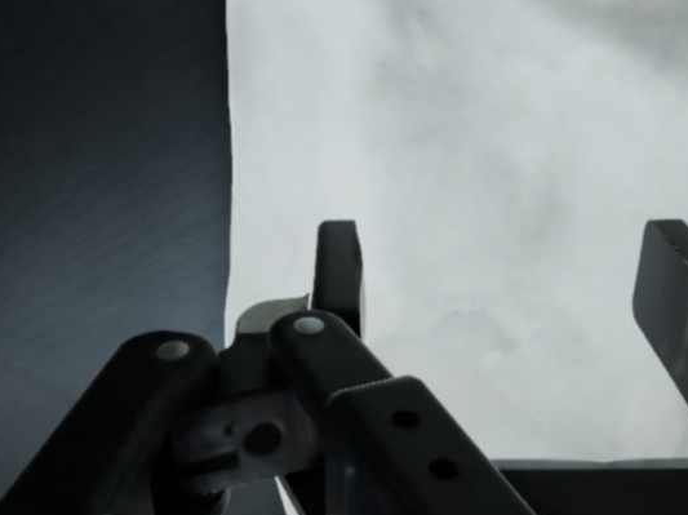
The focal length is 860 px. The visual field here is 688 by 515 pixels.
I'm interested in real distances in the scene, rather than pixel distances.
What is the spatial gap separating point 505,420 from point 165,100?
168 mm

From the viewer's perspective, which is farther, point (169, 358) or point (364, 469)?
point (169, 358)

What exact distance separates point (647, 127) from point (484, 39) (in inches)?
2.15

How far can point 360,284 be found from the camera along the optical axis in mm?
136

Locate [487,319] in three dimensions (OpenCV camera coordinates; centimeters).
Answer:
(5.1, 2.2, 30.7)

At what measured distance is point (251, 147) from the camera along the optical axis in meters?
0.28

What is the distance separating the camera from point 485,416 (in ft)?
1.05

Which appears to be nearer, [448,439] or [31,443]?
[448,439]

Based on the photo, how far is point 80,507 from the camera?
8.8 cm

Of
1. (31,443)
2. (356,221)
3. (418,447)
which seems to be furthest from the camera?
(31,443)

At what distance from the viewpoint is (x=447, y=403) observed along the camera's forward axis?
31.9cm

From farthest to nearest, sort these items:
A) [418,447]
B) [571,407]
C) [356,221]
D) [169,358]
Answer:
1. [571,407]
2. [356,221]
3. [169,358]
4. [418,447]

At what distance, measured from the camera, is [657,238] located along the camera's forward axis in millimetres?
156

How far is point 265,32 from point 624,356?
0.17m

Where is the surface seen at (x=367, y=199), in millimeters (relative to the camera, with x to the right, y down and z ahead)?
(8, -19, 279)

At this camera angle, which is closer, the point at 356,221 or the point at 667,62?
the point at 667,62

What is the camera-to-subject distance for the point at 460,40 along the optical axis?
0.854 feet

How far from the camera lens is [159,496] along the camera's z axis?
12.2cm

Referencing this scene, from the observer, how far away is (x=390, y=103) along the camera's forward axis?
0.27m

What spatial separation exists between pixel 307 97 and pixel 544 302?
110 millimetres

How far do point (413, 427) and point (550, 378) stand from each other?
230mm

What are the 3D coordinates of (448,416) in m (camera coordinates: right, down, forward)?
(0.012, 0.018, 0.095)

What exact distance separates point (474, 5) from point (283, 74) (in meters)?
0.06
